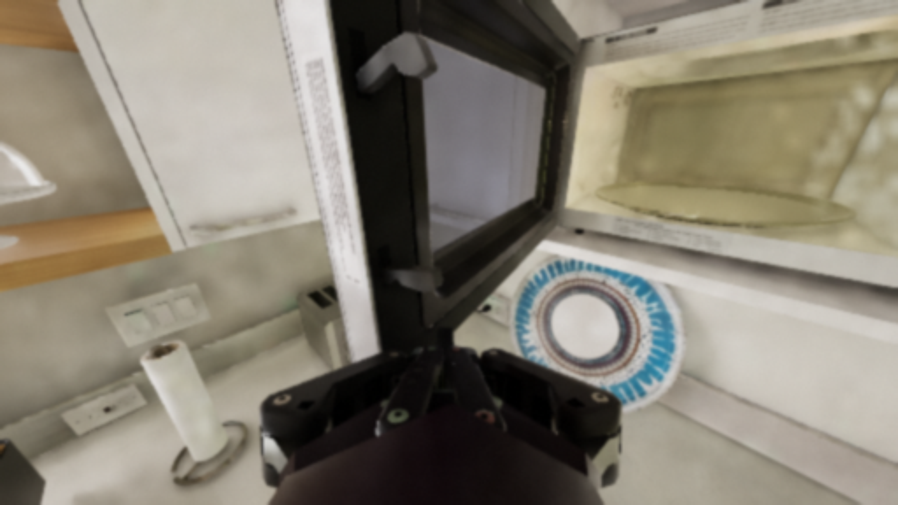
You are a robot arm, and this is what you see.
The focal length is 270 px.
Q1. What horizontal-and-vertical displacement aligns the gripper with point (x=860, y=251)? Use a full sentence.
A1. Aiming the tool tip at point (x=860, y=251) without moving forward requires 40.1 cm to the right and 5.6 cm up.

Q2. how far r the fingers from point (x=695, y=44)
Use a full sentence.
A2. The gap between the jaw tips and point (x=695, y=44) is about 41.0 cm.

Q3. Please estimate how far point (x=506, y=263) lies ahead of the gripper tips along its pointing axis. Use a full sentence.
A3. To be level with point (x=506, y=263), the gripper must still advance 11.2 cm.

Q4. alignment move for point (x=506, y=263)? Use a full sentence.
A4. You point straight at point (x=506, y=263) after moving 6.3 cm to the right and 4.1 cm up.

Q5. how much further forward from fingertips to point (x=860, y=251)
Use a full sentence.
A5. To be level with point (x=860, y=251), the gripper must still advance 8.6 cm.

